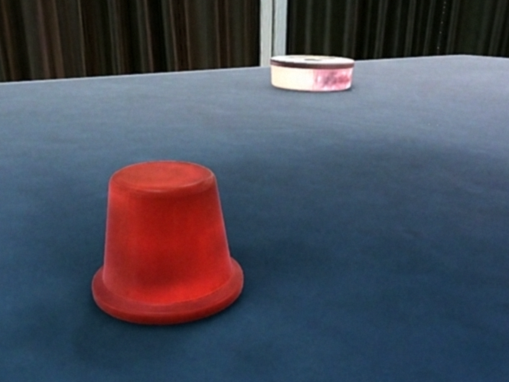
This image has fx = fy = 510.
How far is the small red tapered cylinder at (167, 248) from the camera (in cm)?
11.2
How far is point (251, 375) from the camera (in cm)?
9.0
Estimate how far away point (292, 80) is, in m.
0.413
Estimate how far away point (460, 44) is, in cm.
104.6
